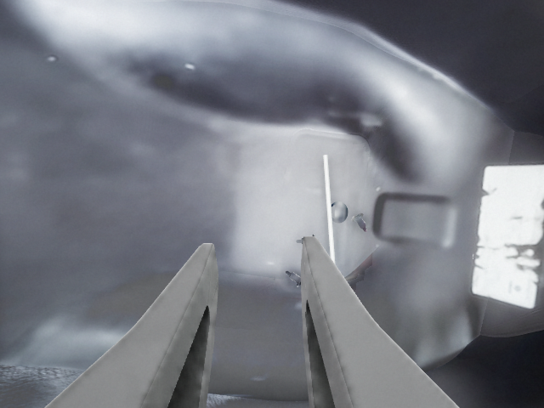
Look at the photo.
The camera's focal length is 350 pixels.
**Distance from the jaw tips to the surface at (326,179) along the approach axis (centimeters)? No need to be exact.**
20 centimeters forward.

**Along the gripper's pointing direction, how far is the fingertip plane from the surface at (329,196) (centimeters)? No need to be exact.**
Approximately 19 centimeters.

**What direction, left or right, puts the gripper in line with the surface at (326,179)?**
Easy: right.

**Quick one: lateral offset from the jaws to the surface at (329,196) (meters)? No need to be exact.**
0.06 meters right or so.

